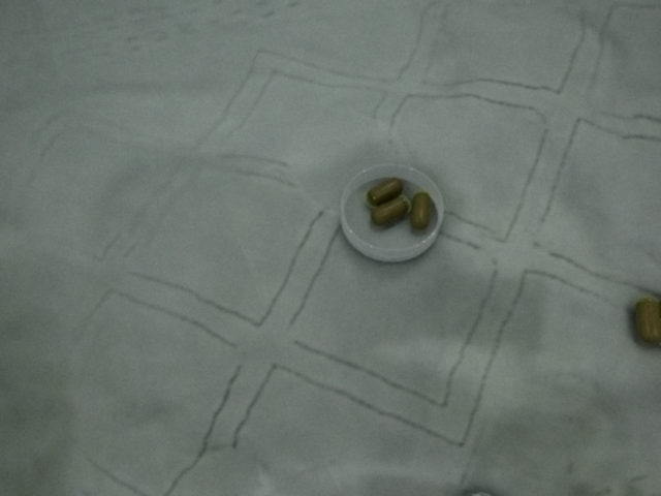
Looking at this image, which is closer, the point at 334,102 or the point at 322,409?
the point at 322,409

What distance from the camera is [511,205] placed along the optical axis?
0.341 metres

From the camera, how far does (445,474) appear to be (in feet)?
0.916

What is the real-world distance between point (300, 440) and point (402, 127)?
227 mm

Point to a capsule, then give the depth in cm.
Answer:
[647,331], 29.3 cm

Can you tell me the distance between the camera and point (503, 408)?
11.47 inches

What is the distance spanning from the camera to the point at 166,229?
0.352m

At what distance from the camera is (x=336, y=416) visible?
11.41 inches

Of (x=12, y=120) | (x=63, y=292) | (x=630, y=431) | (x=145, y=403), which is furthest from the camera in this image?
(x=12, y=120)

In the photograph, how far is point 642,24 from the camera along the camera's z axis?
360mm

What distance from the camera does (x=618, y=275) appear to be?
12.35 inches

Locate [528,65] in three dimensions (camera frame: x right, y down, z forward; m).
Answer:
(0.144, -0.133, 0.362)

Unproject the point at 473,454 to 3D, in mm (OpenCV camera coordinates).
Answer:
(81, 116, 281)

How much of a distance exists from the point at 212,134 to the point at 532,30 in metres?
0.259

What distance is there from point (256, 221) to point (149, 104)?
15.9cm

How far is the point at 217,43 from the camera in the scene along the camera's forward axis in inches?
17.10

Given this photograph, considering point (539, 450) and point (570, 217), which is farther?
point (570, 217)

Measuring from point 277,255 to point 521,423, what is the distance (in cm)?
17.8
